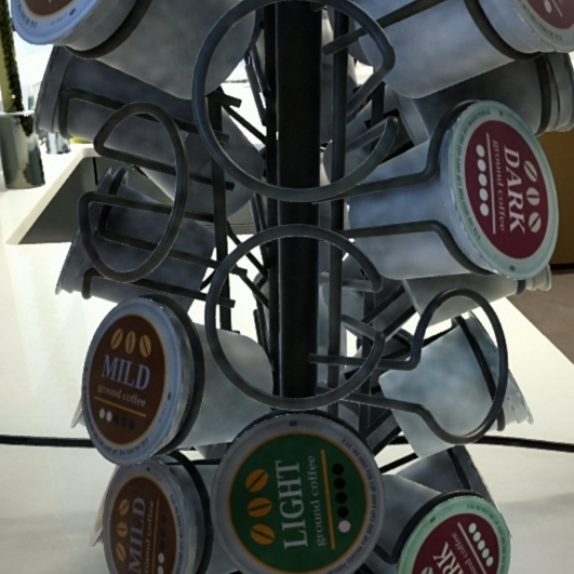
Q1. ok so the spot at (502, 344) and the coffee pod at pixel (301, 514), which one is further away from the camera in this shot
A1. spot at (502, 344)

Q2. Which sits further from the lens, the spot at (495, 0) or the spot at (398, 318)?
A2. spot at (398, 318)

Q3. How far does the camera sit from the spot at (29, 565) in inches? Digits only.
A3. 13.0

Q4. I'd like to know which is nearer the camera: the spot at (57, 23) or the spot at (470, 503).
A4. spot at (57, 23)

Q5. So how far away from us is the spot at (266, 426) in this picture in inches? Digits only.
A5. 7.8

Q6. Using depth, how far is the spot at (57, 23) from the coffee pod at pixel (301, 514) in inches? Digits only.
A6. 5.6

